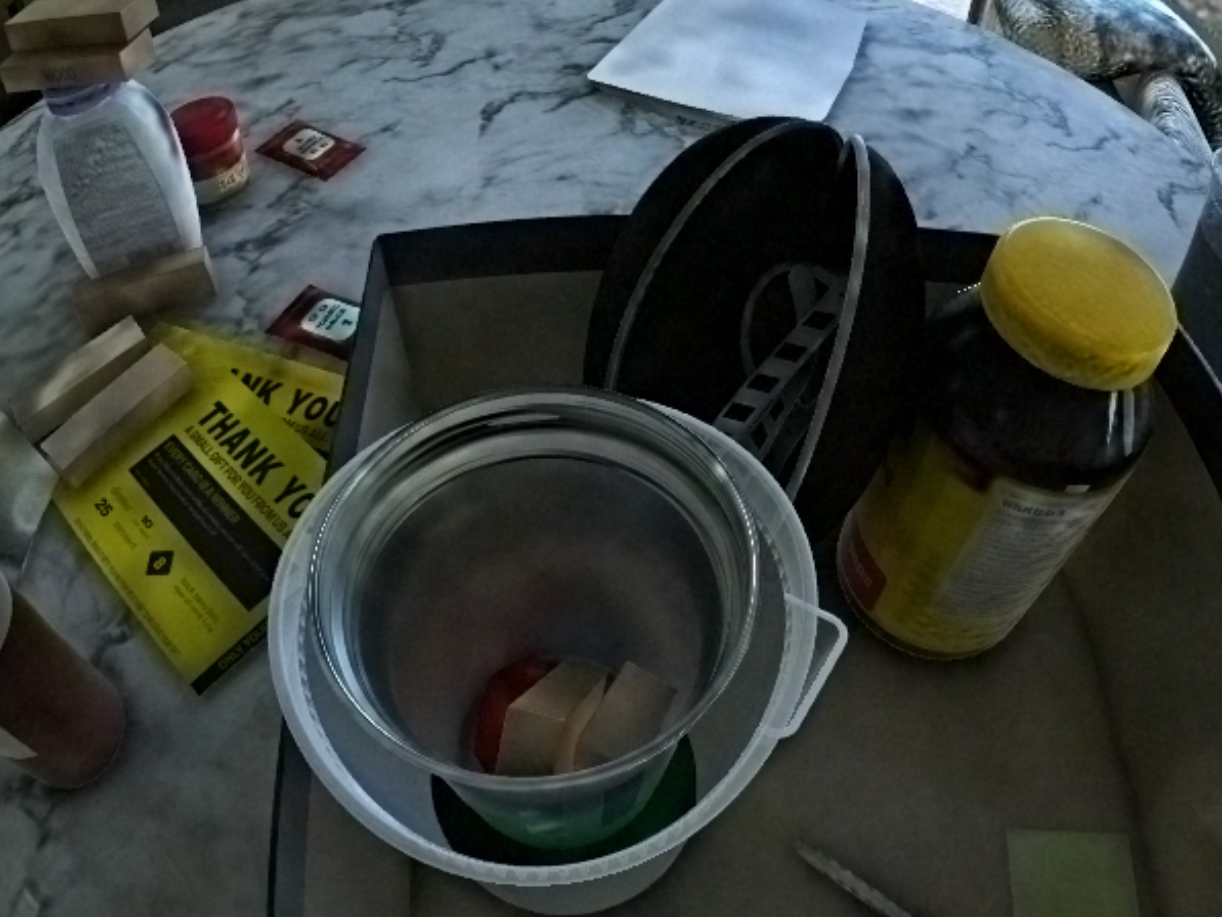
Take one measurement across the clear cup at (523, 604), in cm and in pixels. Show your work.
Real span: about 9.7 cm
Endpoints: (408, 761), (665, 413)
Span in the image = sqrt((665 - 408)^2 + (761 - 413)^2) = 433 px
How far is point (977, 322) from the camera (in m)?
0.244
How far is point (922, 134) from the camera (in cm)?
54.3
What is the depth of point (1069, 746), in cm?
32.7
